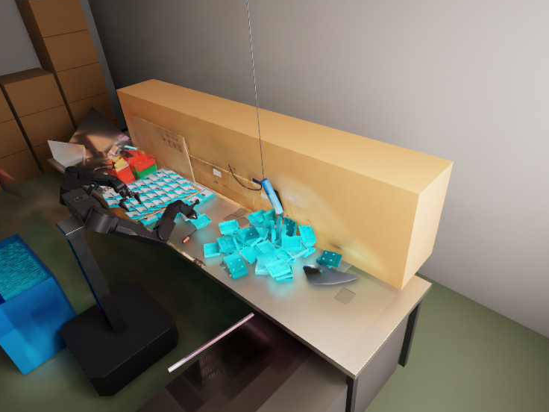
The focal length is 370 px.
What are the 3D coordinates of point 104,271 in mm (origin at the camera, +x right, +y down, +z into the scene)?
(-1548, 592, 3377)

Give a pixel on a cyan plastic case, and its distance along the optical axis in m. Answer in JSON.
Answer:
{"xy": [238, 265], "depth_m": 2.196}

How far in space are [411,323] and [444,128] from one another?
1.246 m

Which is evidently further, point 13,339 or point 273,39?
point 273,39

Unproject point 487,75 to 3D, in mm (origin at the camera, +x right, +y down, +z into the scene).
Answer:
(1197, -736, 2112)

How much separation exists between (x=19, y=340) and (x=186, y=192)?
1477 millimetres

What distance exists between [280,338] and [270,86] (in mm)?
2252

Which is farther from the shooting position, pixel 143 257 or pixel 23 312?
pixel 143 257

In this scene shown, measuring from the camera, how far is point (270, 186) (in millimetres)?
2319

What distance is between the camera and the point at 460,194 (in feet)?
8.357

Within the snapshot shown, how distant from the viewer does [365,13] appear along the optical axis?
2.449 meters

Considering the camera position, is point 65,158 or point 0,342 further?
point 65,158

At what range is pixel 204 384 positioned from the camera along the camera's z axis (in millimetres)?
1830

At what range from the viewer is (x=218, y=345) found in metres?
2.007

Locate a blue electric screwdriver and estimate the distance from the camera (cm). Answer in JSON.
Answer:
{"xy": [264, 182], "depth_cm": 229.7}

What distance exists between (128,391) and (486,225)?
2.607 metres

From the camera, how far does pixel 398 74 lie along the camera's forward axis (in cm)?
247.7

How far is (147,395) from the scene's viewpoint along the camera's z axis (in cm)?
239.5

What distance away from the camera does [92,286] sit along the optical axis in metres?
2.276
